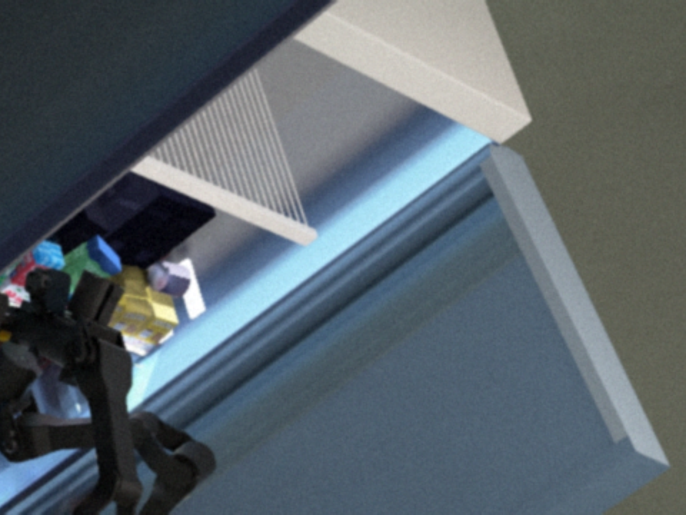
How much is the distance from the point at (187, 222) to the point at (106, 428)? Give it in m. My estimate is 0.61 m.
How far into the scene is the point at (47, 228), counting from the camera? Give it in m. 3.72 m, roughly.
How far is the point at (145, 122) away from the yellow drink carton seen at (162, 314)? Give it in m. Roughly 0.71 m in a straight line.
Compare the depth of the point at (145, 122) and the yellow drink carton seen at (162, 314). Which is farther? I'd go with the yellow drink carton seen at (162, 314).
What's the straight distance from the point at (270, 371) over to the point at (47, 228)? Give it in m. My estimate is 0.63 m.
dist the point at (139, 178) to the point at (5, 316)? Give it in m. Somewhere around 0.39 m.
